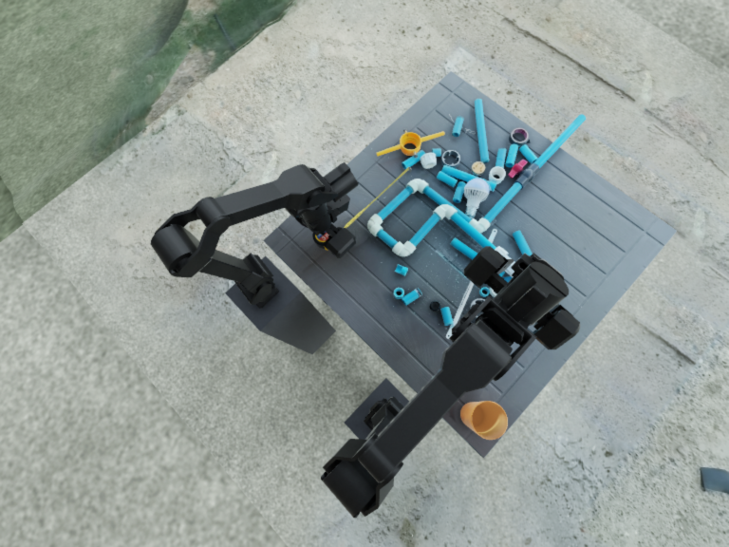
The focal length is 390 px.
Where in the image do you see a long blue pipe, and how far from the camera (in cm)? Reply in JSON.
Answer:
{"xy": [481, 128], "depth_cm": 106.4}

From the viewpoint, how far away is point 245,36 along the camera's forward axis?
7.237 ft

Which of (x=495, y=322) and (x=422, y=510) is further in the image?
(x=422, y=510)

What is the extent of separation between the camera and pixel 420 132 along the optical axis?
1099 millimetres

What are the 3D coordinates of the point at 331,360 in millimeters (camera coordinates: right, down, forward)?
(-139, 368, 1641)

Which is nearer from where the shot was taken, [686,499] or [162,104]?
[686,499]

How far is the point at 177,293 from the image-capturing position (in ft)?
5.664

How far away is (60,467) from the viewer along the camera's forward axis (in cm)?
155.8

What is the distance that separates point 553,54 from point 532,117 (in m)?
0.403

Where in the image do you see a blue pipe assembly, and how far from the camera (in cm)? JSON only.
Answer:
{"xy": [447, 209], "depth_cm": 96.9}

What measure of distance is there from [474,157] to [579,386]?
110.8 centimetres

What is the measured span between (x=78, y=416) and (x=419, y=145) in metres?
1.724

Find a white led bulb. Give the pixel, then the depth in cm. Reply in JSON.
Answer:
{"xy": [472, 190], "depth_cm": 97.5}

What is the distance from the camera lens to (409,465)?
1531 millimetres

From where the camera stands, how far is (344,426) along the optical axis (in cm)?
157.4

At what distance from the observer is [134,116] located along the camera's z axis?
203.0cm

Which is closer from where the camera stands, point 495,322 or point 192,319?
point 495,322

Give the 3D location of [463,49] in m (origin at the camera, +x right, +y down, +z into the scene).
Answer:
(0.520, -1.171, 2.031)

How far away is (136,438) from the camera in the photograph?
1582 millimetres

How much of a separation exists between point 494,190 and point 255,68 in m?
1.621

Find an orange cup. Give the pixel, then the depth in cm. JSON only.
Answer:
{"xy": [485, 418], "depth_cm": 85.9}
